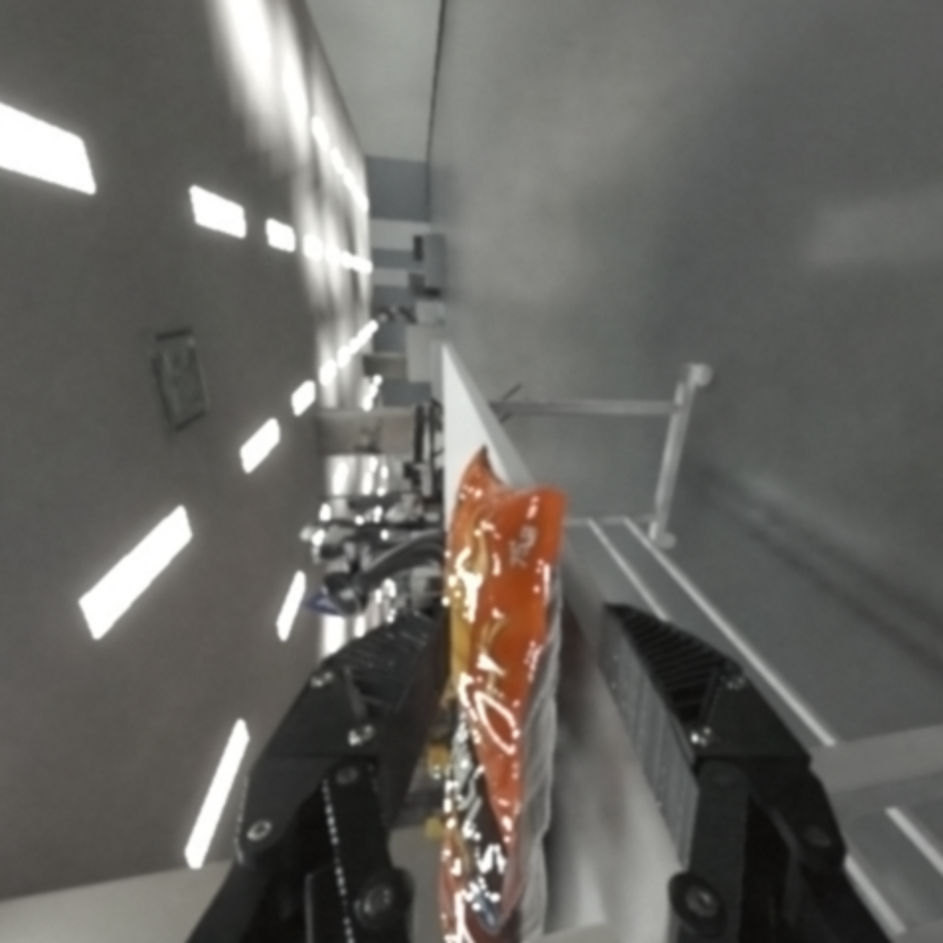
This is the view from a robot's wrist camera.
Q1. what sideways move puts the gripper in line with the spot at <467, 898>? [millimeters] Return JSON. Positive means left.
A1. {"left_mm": 32}

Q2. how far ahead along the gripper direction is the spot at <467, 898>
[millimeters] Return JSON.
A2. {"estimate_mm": 59}

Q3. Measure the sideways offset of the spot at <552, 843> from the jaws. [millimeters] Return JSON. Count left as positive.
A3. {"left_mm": -18}

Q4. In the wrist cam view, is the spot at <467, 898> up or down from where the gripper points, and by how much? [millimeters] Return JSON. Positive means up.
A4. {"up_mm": -200}

